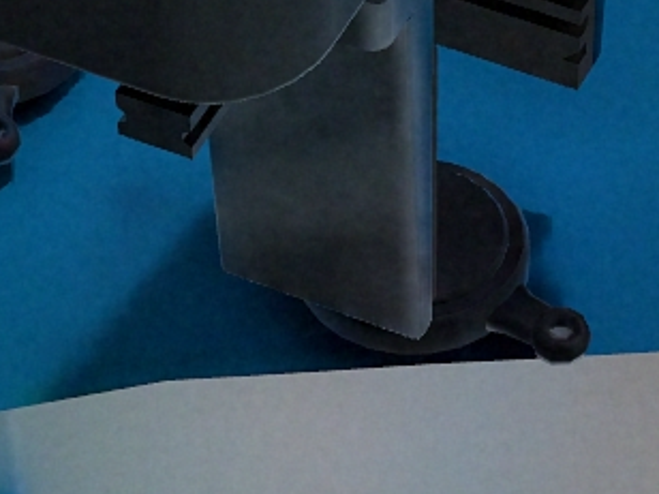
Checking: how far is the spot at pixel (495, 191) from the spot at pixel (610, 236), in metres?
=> 0.015 metres
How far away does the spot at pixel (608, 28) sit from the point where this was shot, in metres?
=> 0.459 metres
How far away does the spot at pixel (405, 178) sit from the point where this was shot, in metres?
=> 0.384 metres
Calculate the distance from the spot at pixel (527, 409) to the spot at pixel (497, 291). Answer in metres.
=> 0.054 metres
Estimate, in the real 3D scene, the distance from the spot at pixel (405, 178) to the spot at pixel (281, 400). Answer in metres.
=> 0.087 metres
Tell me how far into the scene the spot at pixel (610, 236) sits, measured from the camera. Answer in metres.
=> 0.436 metres
